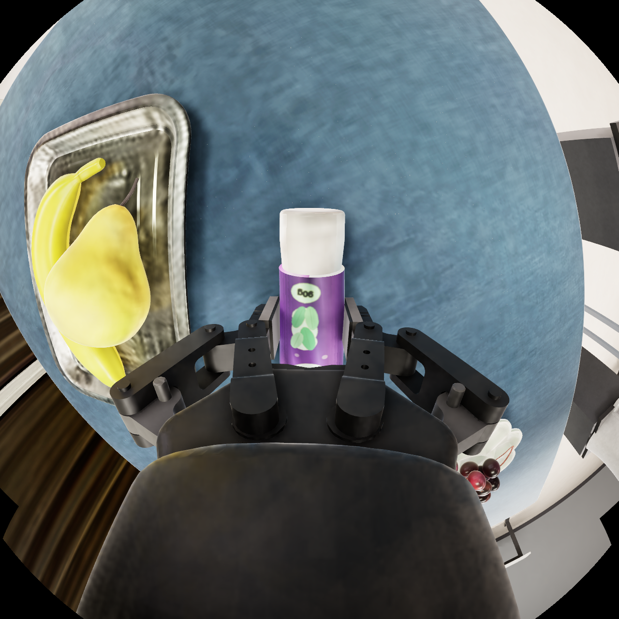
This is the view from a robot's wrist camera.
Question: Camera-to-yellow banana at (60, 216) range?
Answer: 0.124 meters

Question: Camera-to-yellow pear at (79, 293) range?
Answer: 0.101 meters

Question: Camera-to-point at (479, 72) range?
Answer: 0.103 meters

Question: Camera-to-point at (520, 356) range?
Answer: 0.189 meters

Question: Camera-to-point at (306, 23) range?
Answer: 0.098 meters

